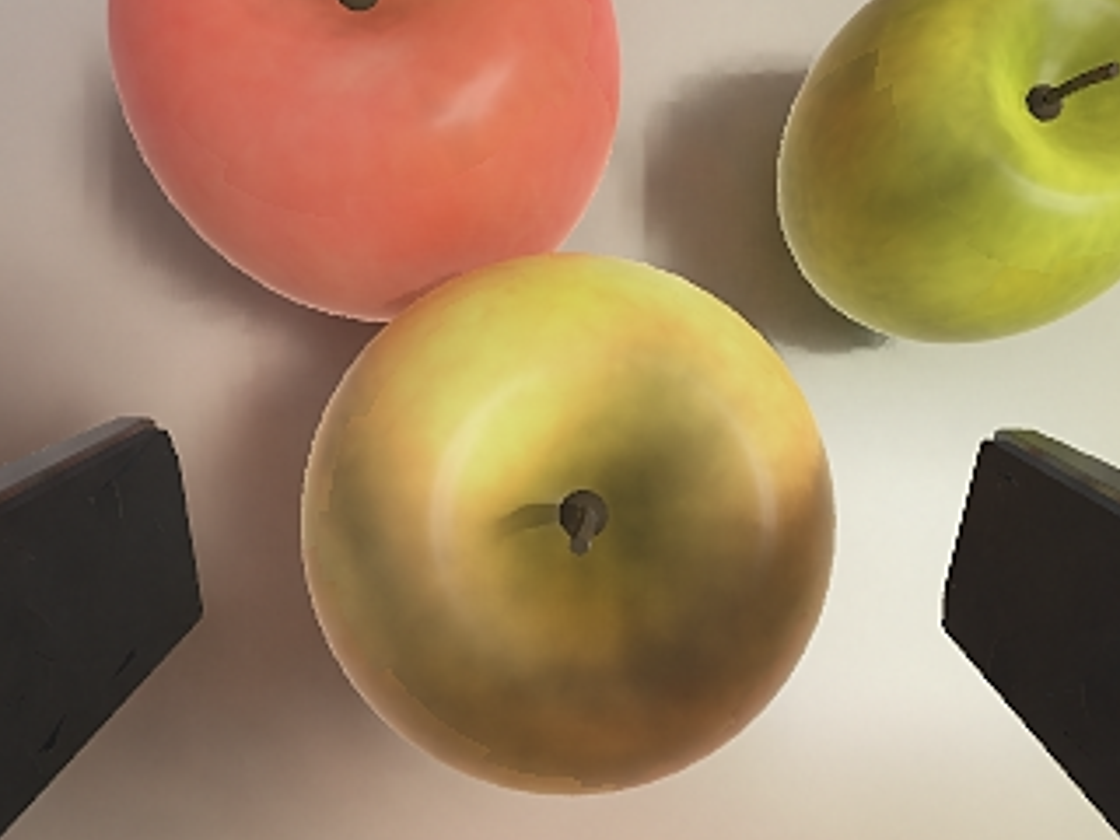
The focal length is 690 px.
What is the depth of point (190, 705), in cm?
13.5
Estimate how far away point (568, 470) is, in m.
0.083
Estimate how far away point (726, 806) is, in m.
0.142
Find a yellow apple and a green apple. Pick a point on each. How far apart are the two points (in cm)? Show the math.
Yellow apple: at (519, 617), depth: about 7.5 cm
Green apple: at (988, 61), depth: about 10.0 cm
Gap in the image plane: about 10.0 cm
Depth gap = 10.0 - 7.5 = 2.5 cm
Straight-line distance = sqrt(gap in the image plane^2 + depth gap^2) = sqrt(10.0^2 + 2.5^2) = 10.3 cm
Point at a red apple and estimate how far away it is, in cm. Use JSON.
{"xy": [379, 155], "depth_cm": 8.6}
